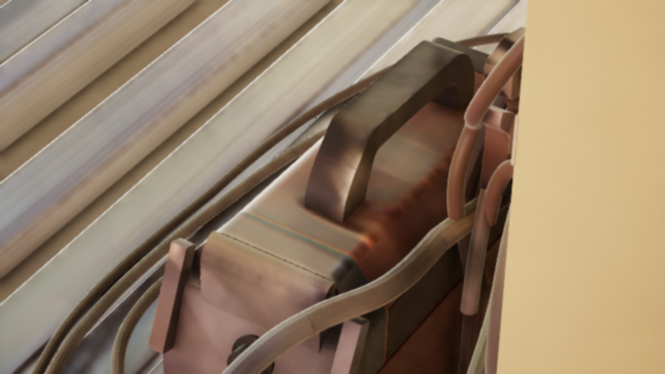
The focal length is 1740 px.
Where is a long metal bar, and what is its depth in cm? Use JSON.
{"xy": [40, 179], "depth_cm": 125.9}
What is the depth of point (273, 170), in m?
1.218
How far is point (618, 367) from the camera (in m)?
0.699
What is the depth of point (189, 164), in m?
1.232
